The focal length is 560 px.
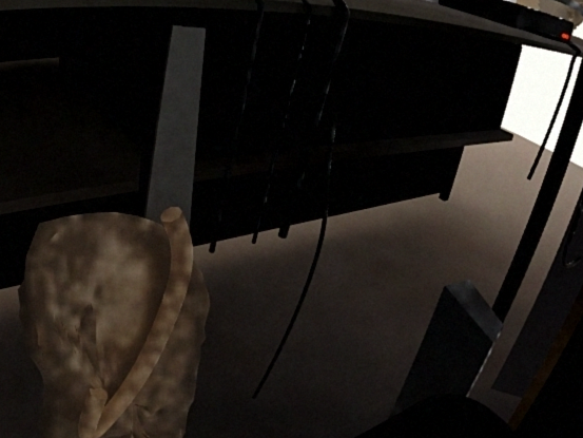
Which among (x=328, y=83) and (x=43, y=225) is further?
(x=328, y=83)

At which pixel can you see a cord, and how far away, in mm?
(581, 10), 768 mm

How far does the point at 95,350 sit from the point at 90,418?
4.3 cm

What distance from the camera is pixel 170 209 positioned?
0.941 feet

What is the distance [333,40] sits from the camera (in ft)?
1.350

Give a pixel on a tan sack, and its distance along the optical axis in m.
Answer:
[102, 377], 0.317 m

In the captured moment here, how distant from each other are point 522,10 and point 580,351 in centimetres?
69.9

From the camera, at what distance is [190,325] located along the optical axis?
0.344 m

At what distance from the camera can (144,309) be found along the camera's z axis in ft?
1.064

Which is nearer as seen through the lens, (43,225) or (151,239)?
(43,225)

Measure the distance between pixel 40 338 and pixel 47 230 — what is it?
68mm

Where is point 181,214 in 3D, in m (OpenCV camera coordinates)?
(-0.056, -0.002, 0.284)

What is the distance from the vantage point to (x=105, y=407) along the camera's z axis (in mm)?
321

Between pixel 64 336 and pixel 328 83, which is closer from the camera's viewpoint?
pixel 64 336

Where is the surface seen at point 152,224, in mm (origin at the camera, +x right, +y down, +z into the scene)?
(-84, 3, 331)

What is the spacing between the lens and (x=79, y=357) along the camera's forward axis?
11.97 inches

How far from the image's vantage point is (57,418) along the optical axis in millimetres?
342

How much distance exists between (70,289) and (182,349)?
0.307ft

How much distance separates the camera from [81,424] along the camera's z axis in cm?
31.0
